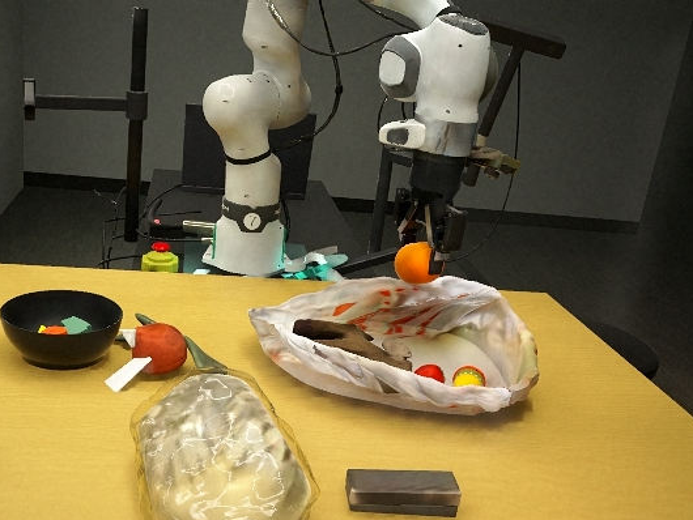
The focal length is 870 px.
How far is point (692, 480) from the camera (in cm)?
110.4
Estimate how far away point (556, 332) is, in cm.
155.2
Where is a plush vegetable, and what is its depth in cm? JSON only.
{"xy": [156, 354], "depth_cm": 119.4}
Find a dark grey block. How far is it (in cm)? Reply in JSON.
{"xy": [446, 491], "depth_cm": 95.7}
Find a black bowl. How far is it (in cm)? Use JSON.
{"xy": [100, 315], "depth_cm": 130.6}
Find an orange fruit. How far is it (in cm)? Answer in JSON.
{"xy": [415, 265], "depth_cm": 125.2}
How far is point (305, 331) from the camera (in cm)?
131.1
